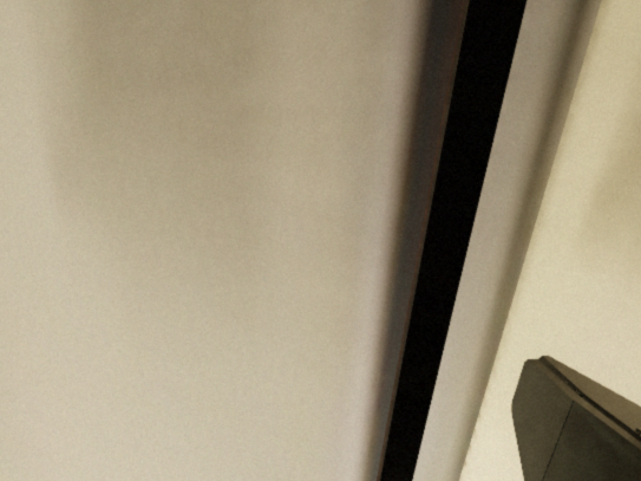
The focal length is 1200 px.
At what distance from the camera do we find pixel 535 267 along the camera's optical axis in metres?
0.173

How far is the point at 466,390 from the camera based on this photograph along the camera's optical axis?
0.195m

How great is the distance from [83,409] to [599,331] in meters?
0.104

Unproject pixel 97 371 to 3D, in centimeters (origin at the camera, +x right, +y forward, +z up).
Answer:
(-4.2, 22.1, -2.4)

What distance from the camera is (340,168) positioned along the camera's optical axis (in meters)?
0.165

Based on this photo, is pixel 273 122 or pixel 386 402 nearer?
pixel 273 122

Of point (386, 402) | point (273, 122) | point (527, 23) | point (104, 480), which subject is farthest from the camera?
point (104, 480)

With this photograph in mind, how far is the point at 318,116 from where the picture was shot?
0.522ft

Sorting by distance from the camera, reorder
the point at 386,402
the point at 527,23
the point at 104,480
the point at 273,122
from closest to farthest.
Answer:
the point at 527,23, the point at 273,122, the point at 386,402, the point at 104,480

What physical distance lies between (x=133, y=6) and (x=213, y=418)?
9.2 centimetres

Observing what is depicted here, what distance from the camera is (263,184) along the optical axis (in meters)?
0.172

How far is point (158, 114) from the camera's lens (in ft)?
0.549

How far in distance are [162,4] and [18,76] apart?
0.030 m

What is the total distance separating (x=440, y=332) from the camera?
306 mm

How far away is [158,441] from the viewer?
0.764 ft

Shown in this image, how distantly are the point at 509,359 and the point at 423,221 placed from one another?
0.034 metres

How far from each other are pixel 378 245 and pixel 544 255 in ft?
0.076

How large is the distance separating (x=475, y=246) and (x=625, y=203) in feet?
0.071

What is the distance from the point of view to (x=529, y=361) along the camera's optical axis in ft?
0.484

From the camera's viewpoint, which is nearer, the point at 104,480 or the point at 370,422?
the point at 370,422

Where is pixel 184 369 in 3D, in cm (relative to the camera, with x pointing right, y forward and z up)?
(-2.4, 21.2, -2.3)

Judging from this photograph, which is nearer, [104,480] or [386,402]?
[386,402]

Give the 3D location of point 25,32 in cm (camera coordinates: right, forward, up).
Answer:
(-4.1, 16.3, 2.9)
